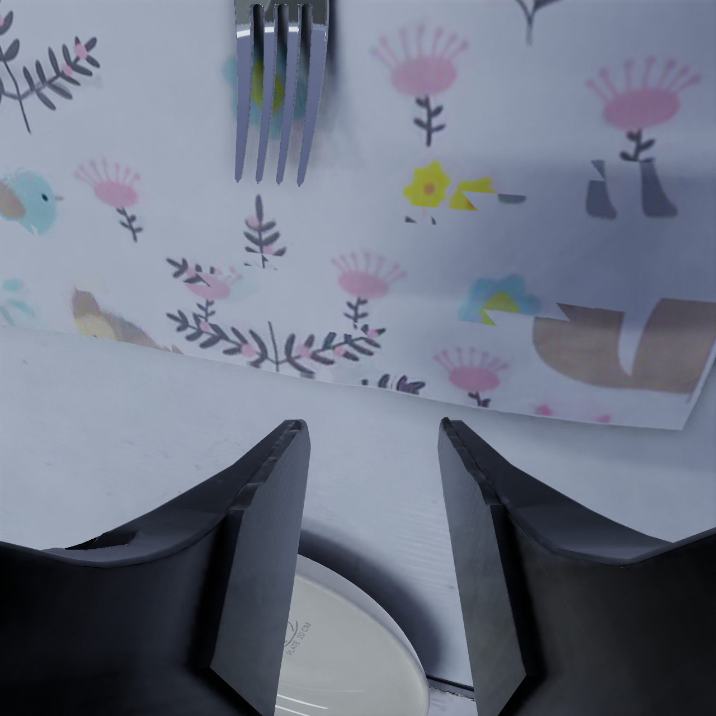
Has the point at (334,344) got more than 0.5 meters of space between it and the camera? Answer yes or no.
No.
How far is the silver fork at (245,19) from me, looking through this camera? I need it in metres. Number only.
0.15
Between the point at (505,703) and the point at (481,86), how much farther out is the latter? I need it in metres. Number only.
0.06
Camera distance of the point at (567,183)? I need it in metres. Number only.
0.15
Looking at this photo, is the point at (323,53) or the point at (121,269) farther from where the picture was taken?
point at (121,269)
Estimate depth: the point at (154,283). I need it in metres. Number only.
0.21
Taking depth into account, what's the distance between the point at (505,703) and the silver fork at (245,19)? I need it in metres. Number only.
0.17
